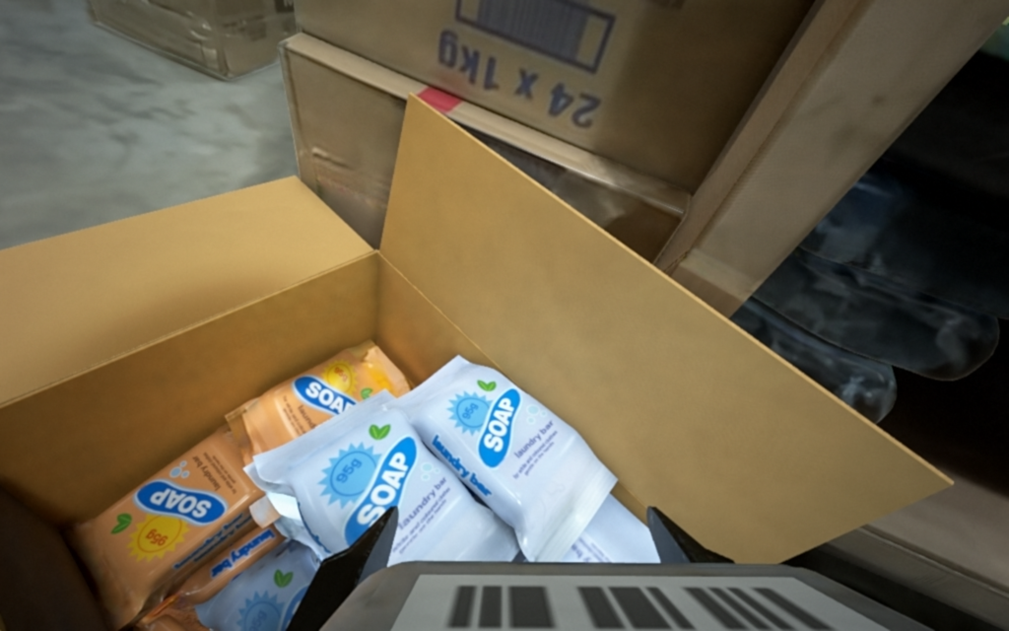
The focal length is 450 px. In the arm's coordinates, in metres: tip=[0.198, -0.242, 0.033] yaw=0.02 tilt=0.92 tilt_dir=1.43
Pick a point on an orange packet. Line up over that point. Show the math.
Orange packet: at (250, 547)
Going straight down, the gripper lands at: (475, 562)
Gap right in the image ≈ -0.157 m
Gap up in the image ≈ 0.035 m
Image right, in the arm's axes = (cos(yaw), sin(yaw)) = (cos(0.02), sin(0.02)) = (1.000, 0.020)
Image up, in the arm's axes = (-sin(yaw), cos(yaw)) = (-0.020, 1.000)
Move = gap right · image right + gap up · image up = -0.157 · (1.000, 0.020) + 0.035 · (-0.020, 1.000) = (-0.158, 0.032) m
Target = tip + move = (0.198, -0.242) + (-0.158, 0.032) = (0.040, -0.210) m
Distance to move = √((-0.158)² + 0.032²) = 0.161 m
Lined up before the move (within 0.02 m)? 0.161 ≥ 0.02, so no
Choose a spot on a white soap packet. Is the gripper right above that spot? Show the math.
White soap packet: at (538, 489)
Going straight down, the gripper lands at: (475, 562)
Gap right in the image ≈ 0.033 m
Gap up in the image ≈ 0.034 m
Image right, in the arm's axes = (cos(yaw), sin(yaw)) = (cos(0.02), sin(0.02)) = (1.000, 0.020)
Image up, in the arm's axes = (-sin(yaw), cos(yaw)) = (-0.020, 1.000)
Move = gap right · image right + gap up · image up = 0.033 · (1.000, 0.020) + 0.034 · (-0.020, 1.000) = (0.032, 0.035) m
Target = tip + move = (0.198, -0.242) + (0.032, 0.035) = (0.230, -0.207) m
Distance to move = √(0.032² + 0.035²) = 0.047 m
Lined up (within 0.02 m)? 0.047 ≥ 0.02, so no
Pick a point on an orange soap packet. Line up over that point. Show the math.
Orange soap packet: at (152, 519)
Going straight down, the gripper lands at: (475, 562)
Gap right in the image ≈ -0.216 m
Gap up in the image ≈ 0.041 m
Image right, in the arm's axes = (cos(yaw), sin(yaw)) = (cos(0.02), sin(0.02)) = (1.000, 0.020)
Image up, in the arm's axes = (-sin(yaw), cos(yaw)) = (-0.020, 1.000)
Move = gap right · image right + gap up · image up = -0.216 · (1.000, 0.020) + 0.041 · (-0.020, 1.000) = (-0.217, 0.037) m
Target = tip + move = (0.198, -0.242) + (-0.217, 0.037) = (-0.019, -0.205) m
Distance to move = √((-0.217)² + 0.037²) = 0.220 m
Lined up before the move (within 0.02 m)? 0.220 ≥ 0.02, so no
